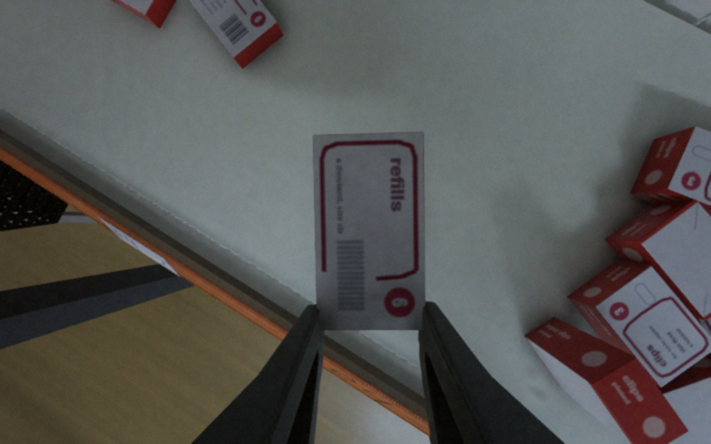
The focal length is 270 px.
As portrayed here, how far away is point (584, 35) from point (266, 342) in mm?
1313

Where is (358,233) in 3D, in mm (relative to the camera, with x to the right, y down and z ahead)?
(1, 4, 91)

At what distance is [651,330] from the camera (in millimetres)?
150

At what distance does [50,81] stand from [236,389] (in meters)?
1.329

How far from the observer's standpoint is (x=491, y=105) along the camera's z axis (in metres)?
0.179

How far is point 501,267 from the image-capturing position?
0.581ft

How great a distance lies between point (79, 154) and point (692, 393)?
406mm

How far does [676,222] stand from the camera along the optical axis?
0.491ft

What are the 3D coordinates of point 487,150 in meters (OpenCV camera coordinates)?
(0.086, -0.047, 0.179)

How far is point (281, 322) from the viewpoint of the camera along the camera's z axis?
173 mm

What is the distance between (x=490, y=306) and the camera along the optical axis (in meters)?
0.177

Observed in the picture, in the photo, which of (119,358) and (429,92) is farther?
(119,358)

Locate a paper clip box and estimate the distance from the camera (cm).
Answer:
(602, 376), 12.1 cm

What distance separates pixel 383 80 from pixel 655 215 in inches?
7.15

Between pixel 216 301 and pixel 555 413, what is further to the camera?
pixel 216 301

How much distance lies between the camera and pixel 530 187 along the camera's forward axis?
177mm

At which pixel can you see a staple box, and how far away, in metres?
[390, 275], 0.091 metres

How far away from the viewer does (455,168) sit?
180mm
